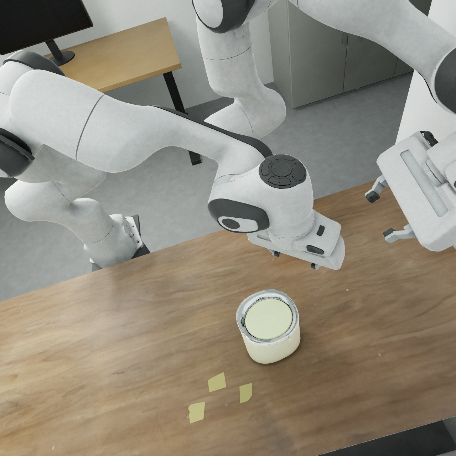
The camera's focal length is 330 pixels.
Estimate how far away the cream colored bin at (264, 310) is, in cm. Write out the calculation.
Physical span ≈ 11.5 cm
Edges: (242, 336), (298, 314)
Span in the image = sqrt((298 - 242)^2 + (336 - 314)^2) = 60 px
Depth = focal length * physical span / span in the image = 330 * 11.5 / 60 = 63.2 cm
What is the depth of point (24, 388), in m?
0.806
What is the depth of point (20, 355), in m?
0.864
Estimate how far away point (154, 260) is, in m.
0.967
